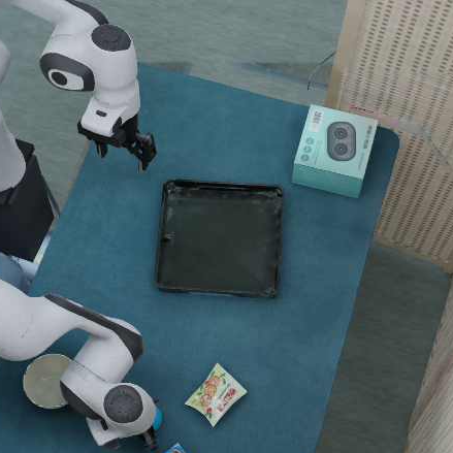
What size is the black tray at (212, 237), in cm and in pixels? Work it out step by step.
True size: about 28.6 cm
Edges: (157, 235), (281, 242)
Size in pixels = sqrt((281 - 157)^2 + (242 - 235)^2) = 124 px
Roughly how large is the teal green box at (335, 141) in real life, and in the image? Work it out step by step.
True size: about 19.0 cm
Edges: (324, 189), (343, 111)
Size in pixels = sqrt((343 - 324)^2 + (189 - 111)^2) = 80 px
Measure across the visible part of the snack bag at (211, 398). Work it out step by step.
True size: about 10.2 cm
Edges: (199, 411), (232, 377)
Size in pixels = sqrt((232 - 199)^2 + (411 - 377)^2) = 47 px
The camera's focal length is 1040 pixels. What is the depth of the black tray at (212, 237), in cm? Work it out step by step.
Depth = focal length * true size / size in pixels = 1040 * 28.6 / 124 = 239.9 cm
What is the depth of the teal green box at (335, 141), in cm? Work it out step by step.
Depth = focal length * true size / size in pixels = 1040 * 19.0 / 80 = 247.0 cm
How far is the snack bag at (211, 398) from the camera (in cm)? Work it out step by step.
Depth = focal length * true size / size in pixels = 1040 * 10.2 / 47 = 225.7 cm
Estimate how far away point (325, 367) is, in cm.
228.8
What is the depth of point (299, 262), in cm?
239.2
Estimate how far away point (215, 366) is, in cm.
225.6
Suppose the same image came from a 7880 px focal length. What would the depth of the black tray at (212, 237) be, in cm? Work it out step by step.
Depth = focal length * true size / size in pixels = 7880 * 28.6 / 124 = 1817.5 cm
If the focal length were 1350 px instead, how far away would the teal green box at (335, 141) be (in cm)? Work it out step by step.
Depth = focal length * true size / size in pixels = 1350 * 19.0 / 80 = 320.6 cm
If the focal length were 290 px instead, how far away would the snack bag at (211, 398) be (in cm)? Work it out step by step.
Depth = focal length * true size / size in pixels = 290 * 10.2 / 47 = 62.9 cm
